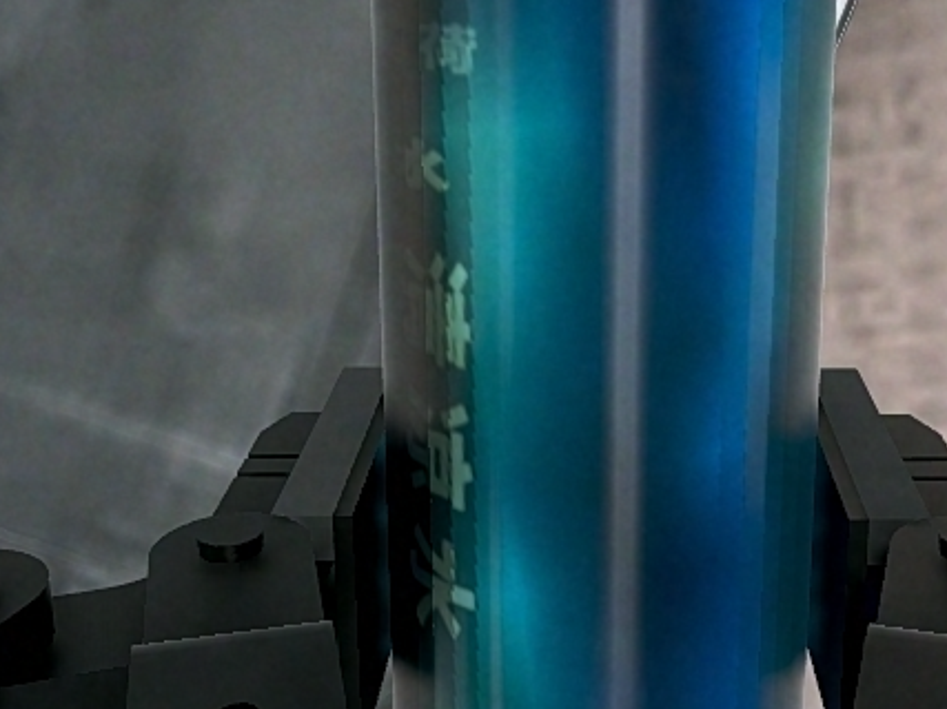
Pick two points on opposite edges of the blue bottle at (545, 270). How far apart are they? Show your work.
Physical size ≈ 3.7 cm
Edge pixels: (379, 270), (824, 270)
Size in the image = 824 - 379 = 445 px
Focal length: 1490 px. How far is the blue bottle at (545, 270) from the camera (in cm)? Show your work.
Depth = focal length * physical size / size in the image = 1490 * 3.7 / 445 = 12.4 cm
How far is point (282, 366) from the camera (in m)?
0.25
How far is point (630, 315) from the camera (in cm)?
11.5
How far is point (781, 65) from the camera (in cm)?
11.6
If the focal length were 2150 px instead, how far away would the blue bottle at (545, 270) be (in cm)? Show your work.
Depth = focal length * physical size / size in the image = 2150 * 3.7 / 445 = 17.9 cm
